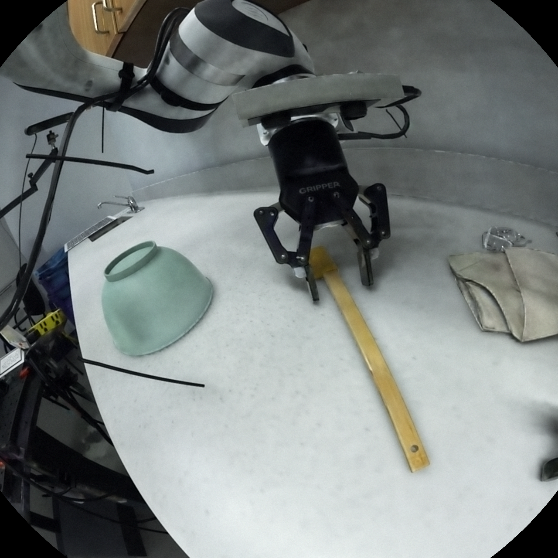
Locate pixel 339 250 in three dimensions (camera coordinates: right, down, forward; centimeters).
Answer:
(8.3, -3.9, 32.2)

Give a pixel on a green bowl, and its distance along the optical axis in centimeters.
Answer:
[137, 291], 22.7 centimeters

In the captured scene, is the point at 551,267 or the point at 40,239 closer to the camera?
the point at 40,239

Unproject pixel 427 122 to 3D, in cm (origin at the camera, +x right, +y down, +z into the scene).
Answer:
(29.0, -30.6, 34.0)

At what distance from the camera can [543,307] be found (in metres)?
0.129

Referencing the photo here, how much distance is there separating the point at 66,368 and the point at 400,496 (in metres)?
0.557

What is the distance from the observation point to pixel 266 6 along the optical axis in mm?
281

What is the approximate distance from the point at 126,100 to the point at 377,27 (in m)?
0.476

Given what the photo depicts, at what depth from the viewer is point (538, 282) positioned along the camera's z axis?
0.492 ft

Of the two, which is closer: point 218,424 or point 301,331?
point 218,424

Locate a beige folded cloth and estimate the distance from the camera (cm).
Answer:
[514,302], 14.9 cm

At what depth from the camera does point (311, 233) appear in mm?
220

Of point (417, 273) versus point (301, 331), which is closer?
point (301, 331)

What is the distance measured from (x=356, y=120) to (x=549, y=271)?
46.2 centimetres

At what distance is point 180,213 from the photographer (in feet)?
2.474

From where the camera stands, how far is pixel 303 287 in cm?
27.5

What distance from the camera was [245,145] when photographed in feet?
2.184

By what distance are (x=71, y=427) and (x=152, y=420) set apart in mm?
1798

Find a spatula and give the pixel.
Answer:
(321,257)

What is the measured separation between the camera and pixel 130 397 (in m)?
0.191
